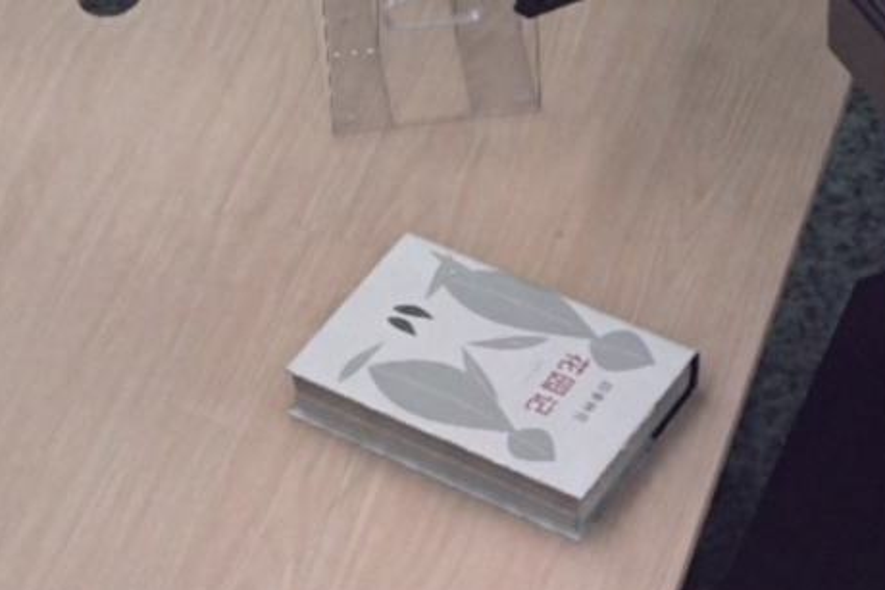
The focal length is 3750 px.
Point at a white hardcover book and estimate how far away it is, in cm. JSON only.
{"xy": [480, 356], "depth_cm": 232.9}
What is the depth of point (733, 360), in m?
2.374
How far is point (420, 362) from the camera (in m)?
2.326
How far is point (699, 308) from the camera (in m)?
2.405
